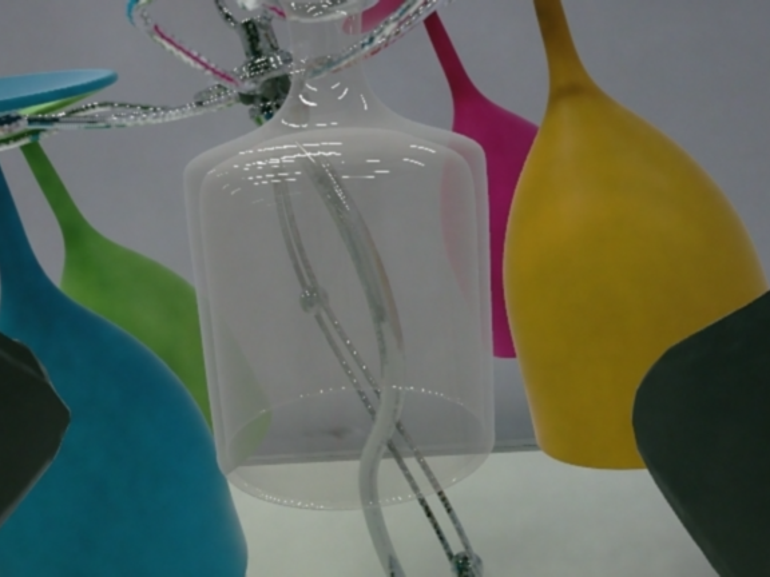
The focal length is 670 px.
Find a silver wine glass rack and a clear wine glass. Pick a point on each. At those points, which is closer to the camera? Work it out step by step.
Silver wine glass rack: at (255, 82), depth ≈ 21.3 cm
Clear wine glass: at (370, 198), depth ≈ 12.2 cm
Compare the depths: 12.2 < 21.3
Closer: clear wine glass
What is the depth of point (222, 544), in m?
0.217
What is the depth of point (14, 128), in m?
0.172
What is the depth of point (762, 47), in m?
0.424
